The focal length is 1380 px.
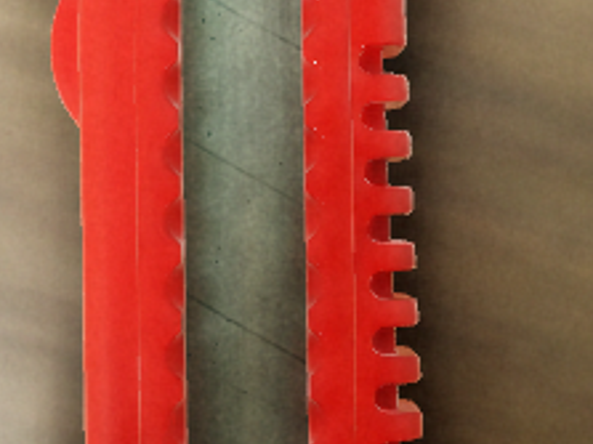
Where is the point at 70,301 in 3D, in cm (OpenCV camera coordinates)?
(-1.8, 0.6, 10.8)

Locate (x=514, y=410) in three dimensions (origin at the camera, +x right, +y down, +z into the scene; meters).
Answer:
(0.017, 0.015, 0.108)

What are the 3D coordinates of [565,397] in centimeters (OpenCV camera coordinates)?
(2.1, 1.4, 10.8)

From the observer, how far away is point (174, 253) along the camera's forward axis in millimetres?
96

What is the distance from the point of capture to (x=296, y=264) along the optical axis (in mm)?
101

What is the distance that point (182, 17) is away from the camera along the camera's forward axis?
0.101m

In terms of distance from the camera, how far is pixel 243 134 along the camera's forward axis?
101 mm

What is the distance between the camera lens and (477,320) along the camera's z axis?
108 millimetres

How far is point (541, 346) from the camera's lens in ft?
0.354

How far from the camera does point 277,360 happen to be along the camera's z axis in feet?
0.330

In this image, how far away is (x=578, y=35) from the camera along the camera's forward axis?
0.354 feet

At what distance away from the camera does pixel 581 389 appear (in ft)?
0.354
